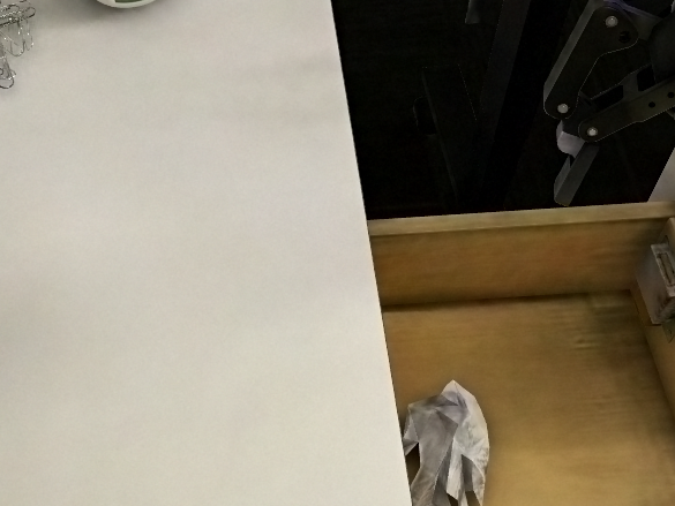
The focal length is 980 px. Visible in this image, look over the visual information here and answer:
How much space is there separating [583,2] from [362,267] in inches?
59.14

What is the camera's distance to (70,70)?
0.582 m

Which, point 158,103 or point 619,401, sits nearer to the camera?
point 158,103

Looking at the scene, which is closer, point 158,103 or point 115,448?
point 115,448

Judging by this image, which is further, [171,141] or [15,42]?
[15,42]

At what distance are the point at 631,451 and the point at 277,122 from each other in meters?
0.302

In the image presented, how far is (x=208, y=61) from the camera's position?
0.590m

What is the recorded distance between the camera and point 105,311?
491mm

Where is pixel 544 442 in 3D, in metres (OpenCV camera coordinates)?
(0.128, 0.118, 0.637)

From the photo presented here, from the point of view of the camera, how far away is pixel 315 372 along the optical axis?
0.478m

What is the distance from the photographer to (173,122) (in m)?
0.562

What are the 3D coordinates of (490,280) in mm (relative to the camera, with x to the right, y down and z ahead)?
(102, 18, 675)

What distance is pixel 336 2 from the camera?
1.847 meters

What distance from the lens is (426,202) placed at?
1.596 metres

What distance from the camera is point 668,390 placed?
656 mm

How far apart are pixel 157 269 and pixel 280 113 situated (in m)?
0.126

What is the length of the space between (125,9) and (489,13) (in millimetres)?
1332
